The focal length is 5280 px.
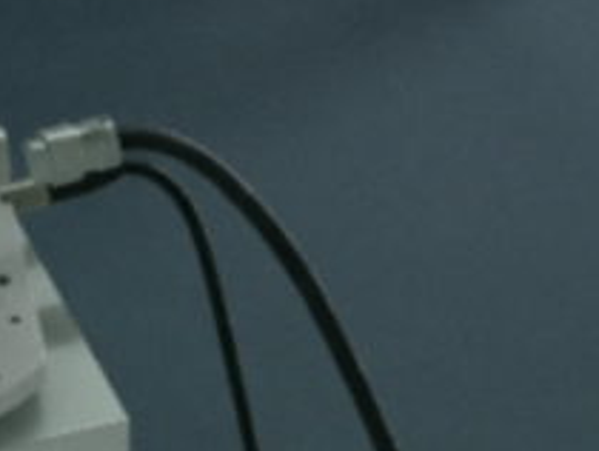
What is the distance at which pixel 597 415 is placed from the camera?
286.6cm

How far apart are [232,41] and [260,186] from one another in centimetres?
13.8

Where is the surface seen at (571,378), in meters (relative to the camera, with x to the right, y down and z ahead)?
(0.149, 0.084, 2.889)

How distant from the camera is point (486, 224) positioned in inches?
117.77

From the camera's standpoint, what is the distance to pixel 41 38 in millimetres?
3113

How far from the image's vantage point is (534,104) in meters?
3.080

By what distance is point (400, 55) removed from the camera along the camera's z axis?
3112 mm

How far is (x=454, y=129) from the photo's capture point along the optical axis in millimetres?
3058

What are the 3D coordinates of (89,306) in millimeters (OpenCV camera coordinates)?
(-116, 45, 2923)

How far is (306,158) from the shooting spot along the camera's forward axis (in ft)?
9.949

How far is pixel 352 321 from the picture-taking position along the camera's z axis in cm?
292.1

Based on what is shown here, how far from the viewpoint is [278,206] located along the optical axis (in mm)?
2997

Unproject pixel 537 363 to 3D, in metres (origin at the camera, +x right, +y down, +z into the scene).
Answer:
(0.131, 0.076, 2.898)
